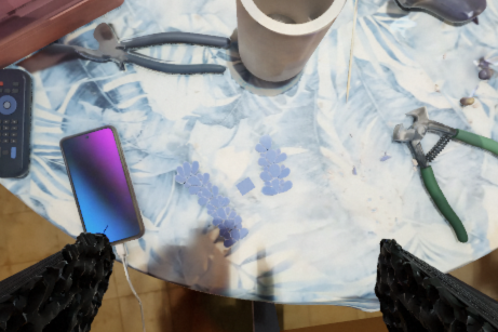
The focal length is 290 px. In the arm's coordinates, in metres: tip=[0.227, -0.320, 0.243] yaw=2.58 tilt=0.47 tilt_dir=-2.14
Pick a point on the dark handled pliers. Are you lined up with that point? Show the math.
Dark handled pliers: pixel (103, 36)
Spot straight below the gripper: (244, 179)
Gap right in the picture ≈ -0.198 m
Gap up in the picture ≈ 0.186 m
Picture right, in the arm's axes = (cos(yaw), sin(yaw)) = (cos(2.58), sin(2.58)) = (-0.846, 0.533)
Picture up, in the arm's axes = (-sin(yaw), cos(yaw)) = (-0.533, -0.846)
Move = gap right * picture right + gap up * picture up = -0.198 * (-0.846, 0.533) + 0.186 * (-0.533, -0.846) = (0.068, -0.263) m
Goal = tip + move = (0.227, -0.320) + (0.068, -0.263) = (0.295, -0.583) m
Distance to move = sqrt(0.068^2 + (-0.263)^2) = 0.272 m
Lined up (within 0.02 m)? 0.272 >= 0.02, so no
